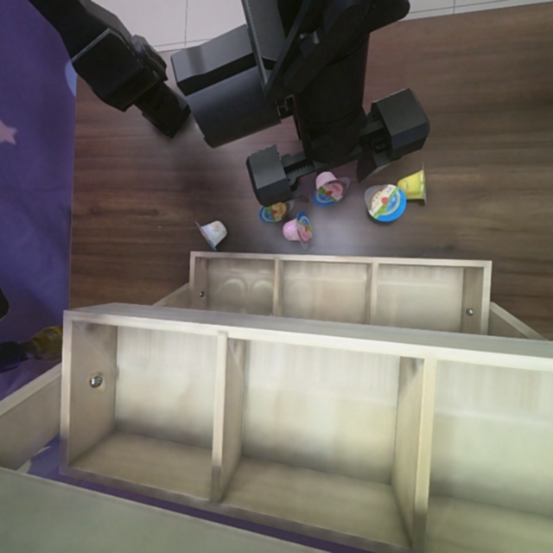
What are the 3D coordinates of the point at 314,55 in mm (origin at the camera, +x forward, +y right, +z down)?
(122, 19, -109)

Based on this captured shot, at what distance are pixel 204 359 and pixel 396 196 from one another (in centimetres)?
31.1

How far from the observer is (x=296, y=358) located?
20.8cm

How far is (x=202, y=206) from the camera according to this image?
423 mm

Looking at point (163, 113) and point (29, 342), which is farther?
point (163, 113)

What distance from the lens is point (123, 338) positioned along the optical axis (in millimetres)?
239

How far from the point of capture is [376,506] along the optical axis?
0.582ft

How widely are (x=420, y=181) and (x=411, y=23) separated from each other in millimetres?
244

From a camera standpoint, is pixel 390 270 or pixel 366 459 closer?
pixel 366 459

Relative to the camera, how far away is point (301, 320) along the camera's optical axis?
205mm

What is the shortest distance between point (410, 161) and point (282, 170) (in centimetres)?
22.0

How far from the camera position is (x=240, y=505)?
173 millimetres

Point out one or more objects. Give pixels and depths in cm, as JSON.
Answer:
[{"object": "pink jelly cup", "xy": [332, 187], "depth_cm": 34.9}, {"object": "yellow jelly cup", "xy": [417, 181], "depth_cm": 32.5}, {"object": "oil bottle", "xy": [44, 340], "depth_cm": 31.7}, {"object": "white jelly cup", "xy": [213, 237], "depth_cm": 38.6}]

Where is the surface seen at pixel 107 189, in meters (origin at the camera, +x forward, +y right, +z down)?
(0.459, -0.314, -0.162)

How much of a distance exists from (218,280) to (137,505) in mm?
307

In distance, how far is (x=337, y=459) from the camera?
0.203 m

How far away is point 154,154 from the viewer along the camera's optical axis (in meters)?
0.440
